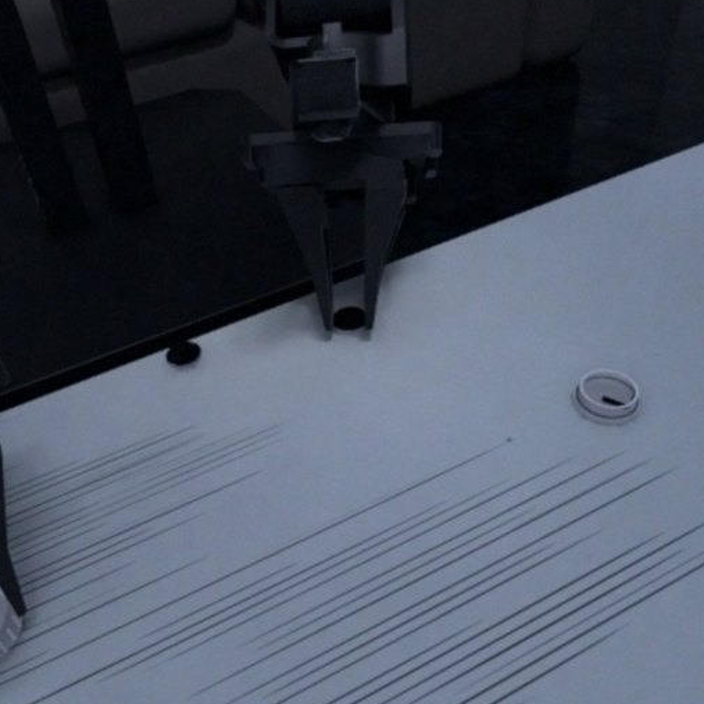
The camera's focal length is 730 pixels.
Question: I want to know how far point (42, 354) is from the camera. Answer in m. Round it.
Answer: Maybe 0.73m.

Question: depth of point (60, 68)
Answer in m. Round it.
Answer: Somewhere near 1.17m.

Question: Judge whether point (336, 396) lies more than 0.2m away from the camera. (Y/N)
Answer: Y

